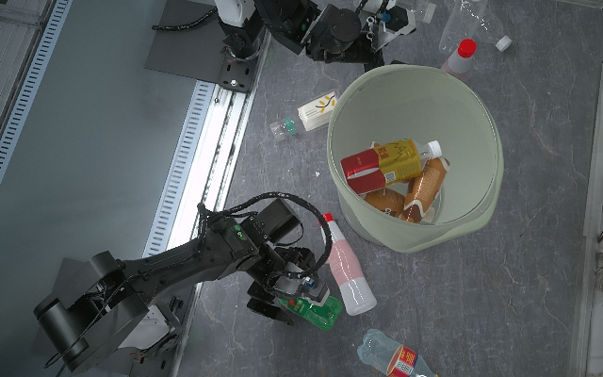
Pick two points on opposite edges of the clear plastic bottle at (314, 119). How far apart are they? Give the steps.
True size ~ 6.7 cm
Opposite edges: (305, 101), (319, 130)
Size in pixels = sqrt((319 - 305)**2 + (130 - 101)**2) = 32 px
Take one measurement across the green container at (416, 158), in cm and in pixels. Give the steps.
True size ~ 29.2 cm
Opposite edges: (385, 66), (444, 241)
Size in pixels = sqrt((444 - 385)**2 + (241 - 66)**2) = 185 px
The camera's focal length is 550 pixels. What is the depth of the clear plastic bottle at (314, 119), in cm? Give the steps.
Distance from the camera = focal length * true size / size in pixels = 550 * 6.7 / 32 = 115.2 cm
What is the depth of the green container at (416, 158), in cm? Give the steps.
Distance from the camera = focal length * true size / size in pixels = 550 * 29.2 / 185 = 86.8 cm
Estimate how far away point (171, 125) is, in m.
1.148
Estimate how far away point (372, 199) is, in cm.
102.9
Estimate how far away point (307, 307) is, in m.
0.990
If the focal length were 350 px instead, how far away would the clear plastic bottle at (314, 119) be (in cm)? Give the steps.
Distance from the camera = focal length * true size / size in pixels = 350 * 6.7 / 32 = 73.3 cm
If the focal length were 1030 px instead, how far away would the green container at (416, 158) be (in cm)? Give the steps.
Distance from the camera = focal length * true size / size in pixels = 1030 * 29.2 / 185 = 162.6 cm
